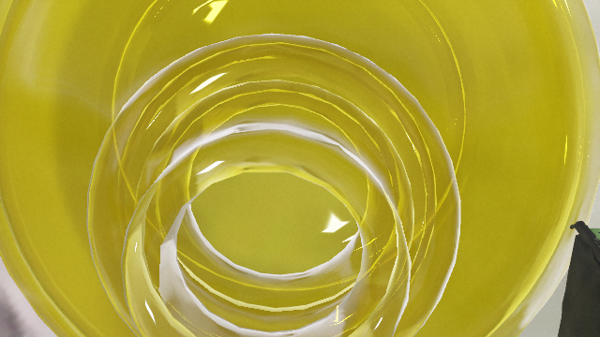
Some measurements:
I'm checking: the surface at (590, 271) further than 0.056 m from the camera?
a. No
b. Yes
b.

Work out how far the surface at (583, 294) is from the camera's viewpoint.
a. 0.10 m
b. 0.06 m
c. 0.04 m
a.

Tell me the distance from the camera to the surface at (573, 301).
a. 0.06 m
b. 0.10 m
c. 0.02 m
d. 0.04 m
b.

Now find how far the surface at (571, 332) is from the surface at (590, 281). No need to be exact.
0.01 m

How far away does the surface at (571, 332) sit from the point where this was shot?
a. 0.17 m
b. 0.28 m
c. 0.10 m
c.

